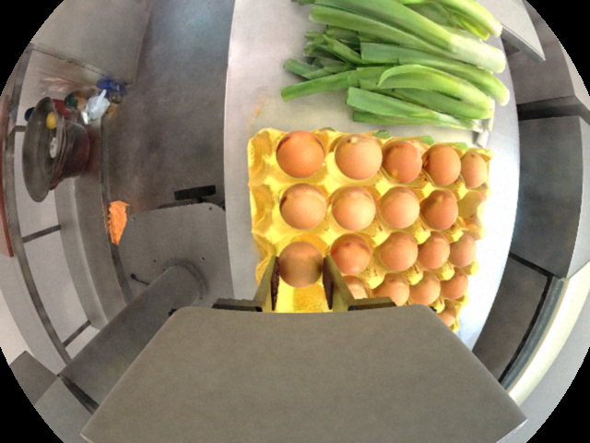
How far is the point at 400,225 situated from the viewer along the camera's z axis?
197 mm

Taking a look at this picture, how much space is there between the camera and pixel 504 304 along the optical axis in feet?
2.047

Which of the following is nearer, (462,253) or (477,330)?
(462,253)

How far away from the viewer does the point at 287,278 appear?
187mm

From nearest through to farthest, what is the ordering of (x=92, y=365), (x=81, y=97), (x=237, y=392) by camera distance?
(x=237, y=392) < (x=92, y=365) < (x=81, y=97)

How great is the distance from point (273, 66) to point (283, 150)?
0.448 ft

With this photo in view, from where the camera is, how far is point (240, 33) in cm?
20.8

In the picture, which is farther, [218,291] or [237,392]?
[218,291]

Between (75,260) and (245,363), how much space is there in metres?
1.687

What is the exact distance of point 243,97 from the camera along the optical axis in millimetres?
230

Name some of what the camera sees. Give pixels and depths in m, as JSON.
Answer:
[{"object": "leek", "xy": [375, 105], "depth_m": 0.198}, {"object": "brown egg", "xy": [300, 260], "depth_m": 0.183}, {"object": "round metal dish", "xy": [48, 179], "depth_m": 0.614}]

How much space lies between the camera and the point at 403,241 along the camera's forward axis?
0.200m

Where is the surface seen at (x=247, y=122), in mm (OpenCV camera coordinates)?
(-56, -116, 237)

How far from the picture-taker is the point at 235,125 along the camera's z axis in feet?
0.780

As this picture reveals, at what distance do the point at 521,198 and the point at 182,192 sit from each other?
142.1cm

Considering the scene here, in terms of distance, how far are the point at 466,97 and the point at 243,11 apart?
0.995ft

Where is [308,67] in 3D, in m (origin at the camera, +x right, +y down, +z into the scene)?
(0.015, -0.173, 0.208)

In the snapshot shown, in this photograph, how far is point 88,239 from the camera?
891 mm
